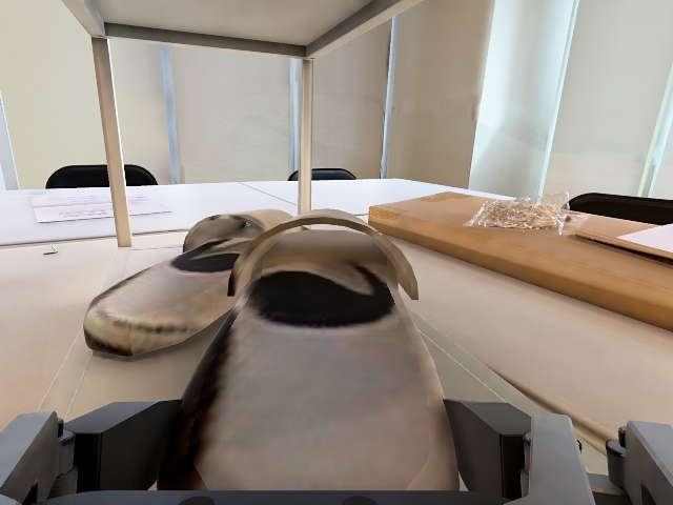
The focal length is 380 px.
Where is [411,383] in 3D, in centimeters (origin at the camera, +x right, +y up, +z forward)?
(2.5, -4.3, 12.5)

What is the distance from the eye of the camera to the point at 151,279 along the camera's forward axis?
30.2cm

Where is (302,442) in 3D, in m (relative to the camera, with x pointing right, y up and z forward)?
(-0.009, -0.049, 0.100)

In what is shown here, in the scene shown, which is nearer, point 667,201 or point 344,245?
point 344,245

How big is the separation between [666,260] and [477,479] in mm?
621

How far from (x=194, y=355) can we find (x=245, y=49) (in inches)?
14.68

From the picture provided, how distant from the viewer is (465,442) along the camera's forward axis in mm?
98

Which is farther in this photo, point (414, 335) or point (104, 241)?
point (104, 241)

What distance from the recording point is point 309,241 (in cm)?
31.8

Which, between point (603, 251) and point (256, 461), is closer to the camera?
point (256, 461)

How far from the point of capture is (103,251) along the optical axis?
70.3 centimetres

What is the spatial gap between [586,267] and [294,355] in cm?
54.8

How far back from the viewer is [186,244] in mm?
395

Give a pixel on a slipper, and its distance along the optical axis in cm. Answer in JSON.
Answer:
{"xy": [321, 355], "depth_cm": 14.1}

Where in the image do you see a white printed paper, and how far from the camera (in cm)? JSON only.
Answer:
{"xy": [66, 203], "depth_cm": 109.2}

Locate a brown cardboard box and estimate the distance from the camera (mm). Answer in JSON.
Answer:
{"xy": [576, 273], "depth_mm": 555}

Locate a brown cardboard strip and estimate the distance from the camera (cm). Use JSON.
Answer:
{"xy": [667, 260], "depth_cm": 53.5}

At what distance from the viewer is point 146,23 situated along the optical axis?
15.93 inches

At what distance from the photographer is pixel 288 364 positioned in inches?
5.29

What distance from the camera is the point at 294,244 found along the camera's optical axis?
30.6 cm

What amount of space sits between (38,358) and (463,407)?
417mm
